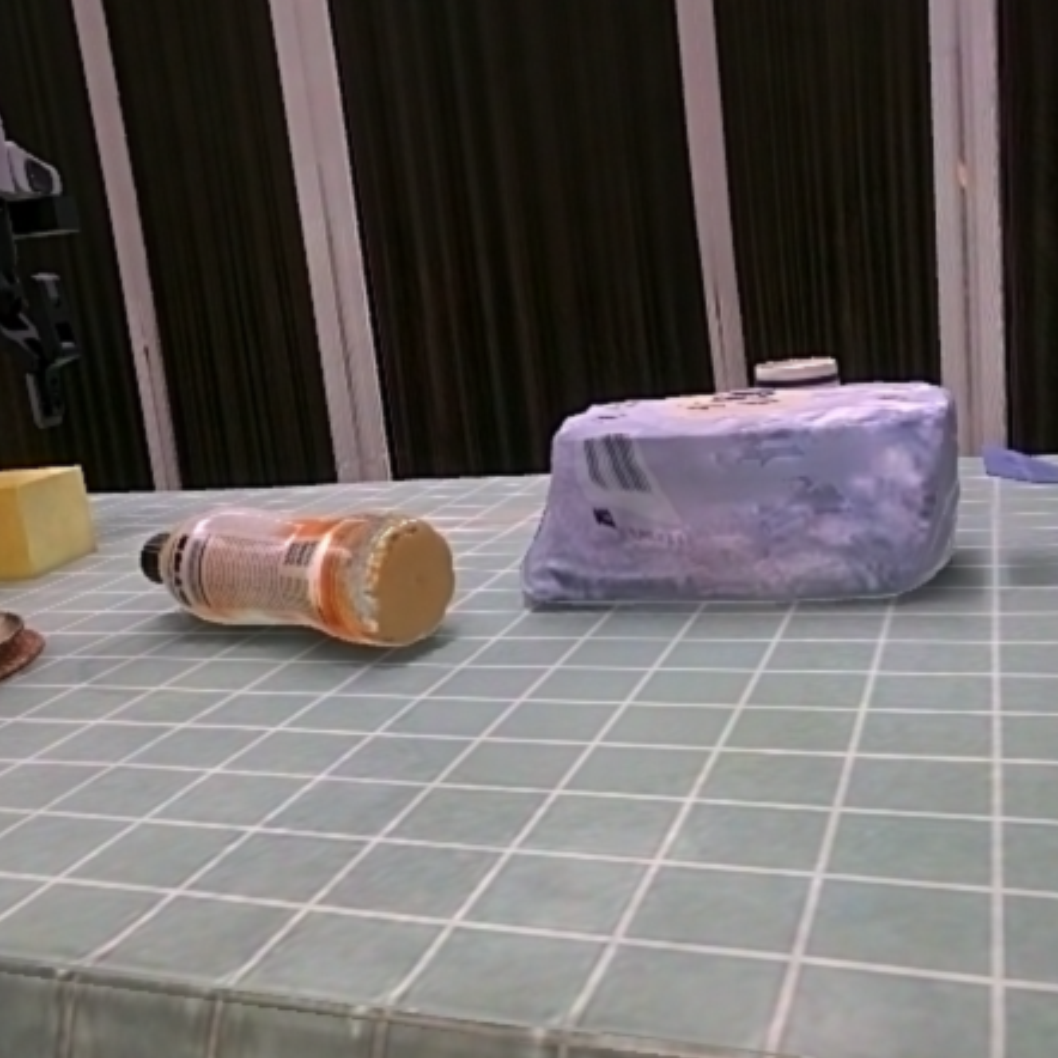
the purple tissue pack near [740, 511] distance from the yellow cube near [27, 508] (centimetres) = 52.4
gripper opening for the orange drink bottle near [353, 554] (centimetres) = 5.3
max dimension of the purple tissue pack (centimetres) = 20.8
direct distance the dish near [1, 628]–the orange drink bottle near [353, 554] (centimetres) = 24.7
